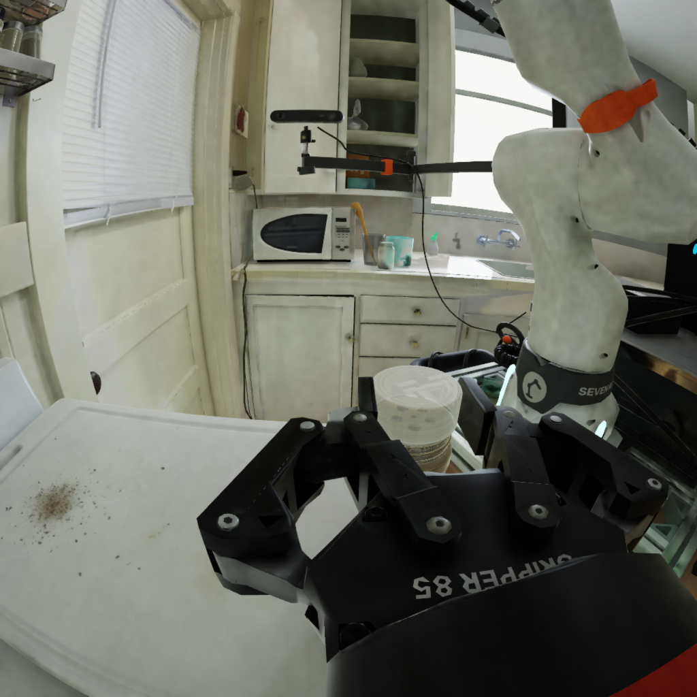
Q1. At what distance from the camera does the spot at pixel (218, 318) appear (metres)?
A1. 1.410 m.

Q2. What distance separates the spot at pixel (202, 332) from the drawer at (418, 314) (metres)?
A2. 0.934 m.

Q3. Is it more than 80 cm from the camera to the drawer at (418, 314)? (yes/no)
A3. Yes.

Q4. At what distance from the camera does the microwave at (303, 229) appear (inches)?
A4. 59.6 in.

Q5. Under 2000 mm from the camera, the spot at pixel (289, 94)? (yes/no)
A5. Yes.

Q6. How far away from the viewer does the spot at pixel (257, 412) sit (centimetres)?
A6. 173.3 cm.

